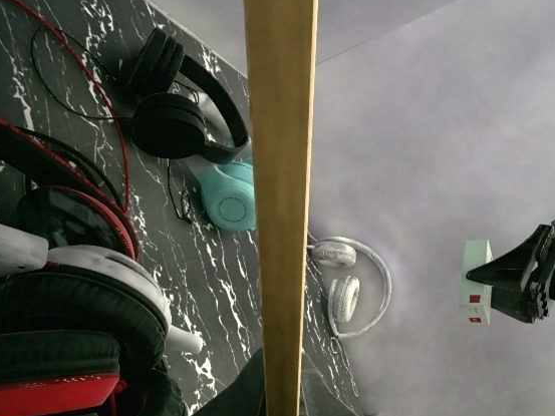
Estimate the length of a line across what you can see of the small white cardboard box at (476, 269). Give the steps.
True span ≈ 12.6 cm
Edges: (473, 324), (478, 239)
Apparent span = √((478 - 473)² + (324 - 239)²) = 85 px
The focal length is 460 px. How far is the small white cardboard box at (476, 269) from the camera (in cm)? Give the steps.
Depth = focal length × true span / apparent span = 460 × 12.6 / 85 = 68.2 cm
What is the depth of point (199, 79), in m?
0.604
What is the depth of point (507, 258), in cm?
64.1
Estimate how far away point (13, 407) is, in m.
0.209
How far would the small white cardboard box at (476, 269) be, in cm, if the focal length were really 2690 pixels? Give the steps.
Depth = focal length × true span / apparent span = 2690 × 12.6 / 85 = 398.8 cm
